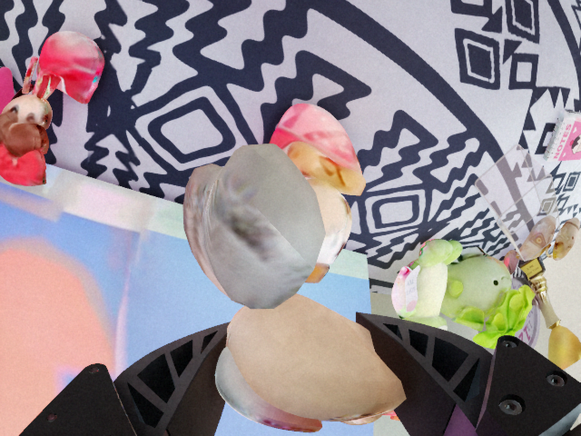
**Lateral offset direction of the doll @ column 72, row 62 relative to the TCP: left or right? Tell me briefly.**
Left, judging by the image.

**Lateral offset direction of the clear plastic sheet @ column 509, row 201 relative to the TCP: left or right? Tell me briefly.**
Right, judging by the image.

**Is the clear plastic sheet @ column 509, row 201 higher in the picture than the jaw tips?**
Yes.

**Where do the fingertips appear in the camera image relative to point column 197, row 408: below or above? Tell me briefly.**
The fingertips appear above point column 197, row 408 in the camera image.

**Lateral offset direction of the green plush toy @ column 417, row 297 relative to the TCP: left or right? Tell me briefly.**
Right, judging by the image.

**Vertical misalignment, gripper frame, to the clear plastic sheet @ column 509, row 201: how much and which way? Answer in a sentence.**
That's 0.06 m up, gripper frame.

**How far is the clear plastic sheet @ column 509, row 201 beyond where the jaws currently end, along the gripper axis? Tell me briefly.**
0.14 m in the pointing direction.

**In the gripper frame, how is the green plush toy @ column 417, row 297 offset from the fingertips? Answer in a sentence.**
Move 0.18 m right, 0.09 m down and 0.23 m forward.

